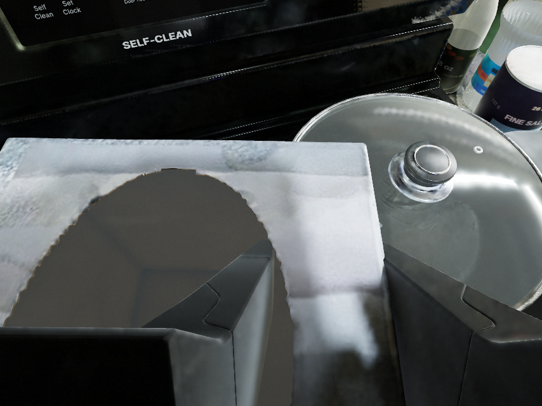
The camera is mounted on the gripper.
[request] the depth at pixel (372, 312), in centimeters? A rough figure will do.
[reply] 8 cm
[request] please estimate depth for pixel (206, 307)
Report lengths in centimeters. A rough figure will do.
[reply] 6 cm
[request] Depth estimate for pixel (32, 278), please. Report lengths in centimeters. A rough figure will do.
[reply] 9 cm
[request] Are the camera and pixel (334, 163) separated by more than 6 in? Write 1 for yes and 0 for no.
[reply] 0
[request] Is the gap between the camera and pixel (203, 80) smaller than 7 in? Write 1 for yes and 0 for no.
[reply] 0
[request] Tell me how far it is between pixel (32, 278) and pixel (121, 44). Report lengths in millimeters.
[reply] 308 mm
